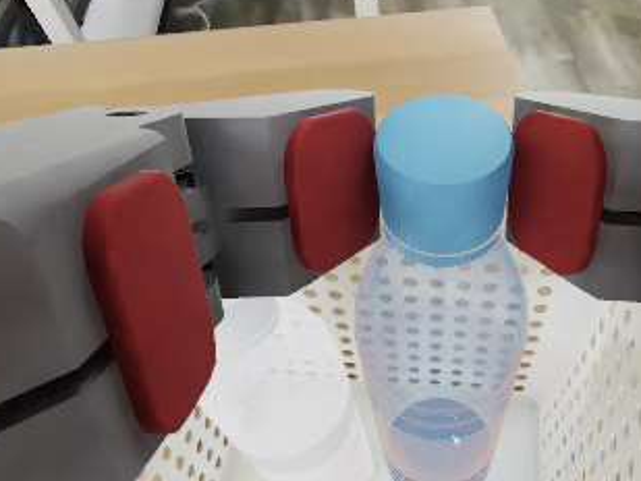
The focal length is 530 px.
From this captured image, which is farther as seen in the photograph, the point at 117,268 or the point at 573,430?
the point at 573,430

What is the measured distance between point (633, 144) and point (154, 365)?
8.1 centimetres

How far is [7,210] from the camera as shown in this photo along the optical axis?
2.06 inches

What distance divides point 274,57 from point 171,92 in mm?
131

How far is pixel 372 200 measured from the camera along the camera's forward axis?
12.7 centimetres

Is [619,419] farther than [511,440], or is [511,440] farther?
[511,440]

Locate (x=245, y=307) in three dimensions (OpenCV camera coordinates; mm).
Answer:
(-24, 25, 194)

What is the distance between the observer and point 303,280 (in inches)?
4.47

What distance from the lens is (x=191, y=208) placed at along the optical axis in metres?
0.097

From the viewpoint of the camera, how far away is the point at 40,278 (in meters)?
0.054

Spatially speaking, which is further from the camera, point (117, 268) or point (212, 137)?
point (212, 137)

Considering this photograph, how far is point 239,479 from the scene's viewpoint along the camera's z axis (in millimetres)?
374

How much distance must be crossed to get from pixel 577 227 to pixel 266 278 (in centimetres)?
6.2

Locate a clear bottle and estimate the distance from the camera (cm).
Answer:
(420, 334), 14.1 cm

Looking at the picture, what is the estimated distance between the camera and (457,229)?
0.385 feet

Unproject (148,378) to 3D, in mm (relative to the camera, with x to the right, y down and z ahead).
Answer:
(-19, 16, 65)

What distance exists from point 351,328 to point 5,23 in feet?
5.173

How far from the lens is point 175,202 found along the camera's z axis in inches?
2.94
